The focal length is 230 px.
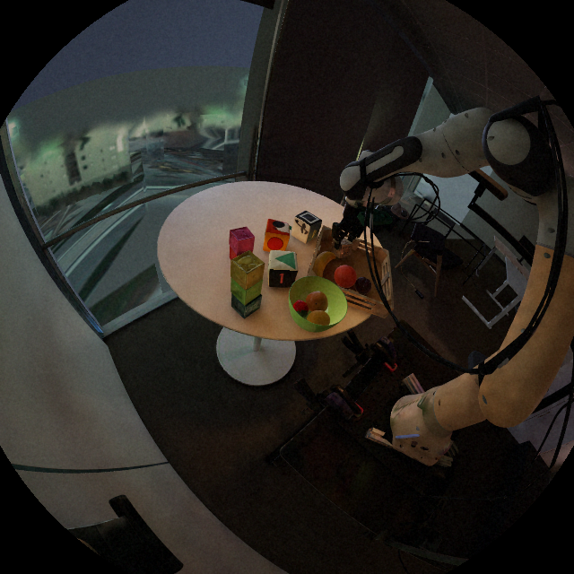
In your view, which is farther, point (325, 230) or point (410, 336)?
point (325, 230)

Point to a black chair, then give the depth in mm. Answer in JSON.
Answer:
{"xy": [434, 247], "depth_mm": 2127}

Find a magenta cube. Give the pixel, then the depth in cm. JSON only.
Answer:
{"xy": [241, 239], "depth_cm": 61.0}

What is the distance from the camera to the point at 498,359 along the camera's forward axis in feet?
0.527

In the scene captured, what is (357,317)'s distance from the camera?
642mm

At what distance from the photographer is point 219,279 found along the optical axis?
63.4 centimetres

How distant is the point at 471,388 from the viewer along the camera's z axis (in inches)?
11.10

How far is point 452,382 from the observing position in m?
0.336

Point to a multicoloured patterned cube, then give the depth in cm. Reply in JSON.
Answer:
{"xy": [278, 235], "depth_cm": 69.6}

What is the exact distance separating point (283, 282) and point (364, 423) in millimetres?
436

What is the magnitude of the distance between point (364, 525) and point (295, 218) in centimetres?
95.1

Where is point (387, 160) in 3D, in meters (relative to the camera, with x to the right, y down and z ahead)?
(0.205, -0.258, 0.378)

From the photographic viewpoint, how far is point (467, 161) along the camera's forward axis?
0.263m

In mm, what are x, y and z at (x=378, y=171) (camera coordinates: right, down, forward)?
(194, -243, 406)

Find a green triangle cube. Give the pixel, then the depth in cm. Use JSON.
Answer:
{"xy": [281, 264], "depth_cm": 60.4}

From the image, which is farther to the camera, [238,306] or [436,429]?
[238,306]

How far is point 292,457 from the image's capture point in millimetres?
400

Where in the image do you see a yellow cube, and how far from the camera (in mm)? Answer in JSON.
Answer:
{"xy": [248, 266], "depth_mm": 469}

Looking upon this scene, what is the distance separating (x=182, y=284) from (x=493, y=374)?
2.316ft

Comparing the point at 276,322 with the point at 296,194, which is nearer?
the point at 276,322

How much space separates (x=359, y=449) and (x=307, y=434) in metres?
0.140

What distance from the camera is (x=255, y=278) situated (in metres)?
0.498
